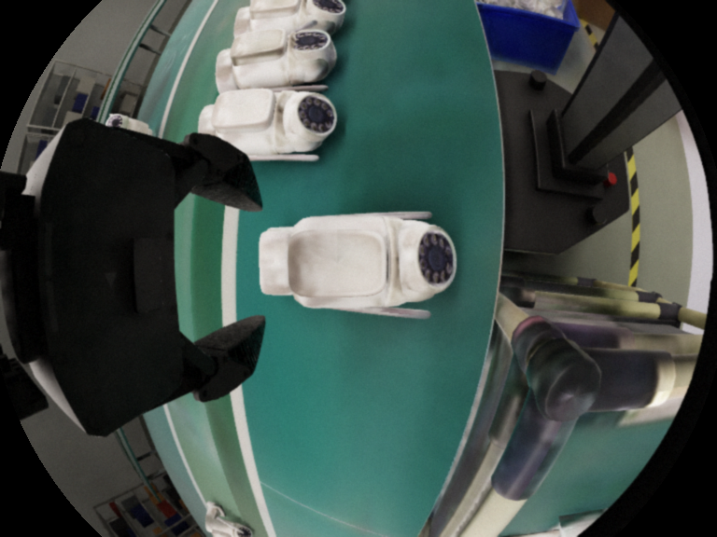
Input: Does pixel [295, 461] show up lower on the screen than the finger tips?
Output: Yes.
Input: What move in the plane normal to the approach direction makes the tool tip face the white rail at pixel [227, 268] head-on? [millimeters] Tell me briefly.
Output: 159 millimetres left and 12 millimetres down.
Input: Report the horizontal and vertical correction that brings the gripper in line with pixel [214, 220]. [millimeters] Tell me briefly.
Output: 200 millimetres left and 72 millimetres up.
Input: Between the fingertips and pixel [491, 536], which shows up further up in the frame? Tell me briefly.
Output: The fingertips are further up in the frame.
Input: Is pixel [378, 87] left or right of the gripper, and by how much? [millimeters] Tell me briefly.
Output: Maybe 94 millimetres right.
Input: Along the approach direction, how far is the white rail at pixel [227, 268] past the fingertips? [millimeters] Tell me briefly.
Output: Approx. 180 millimetres.
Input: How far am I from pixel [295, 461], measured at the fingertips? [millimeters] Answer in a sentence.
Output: The fingertips are 397 millimetres from pixel [295, 461].
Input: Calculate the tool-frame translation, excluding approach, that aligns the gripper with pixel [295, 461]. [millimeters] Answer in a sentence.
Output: It's 52 millimetres left and 364 millimetres down.
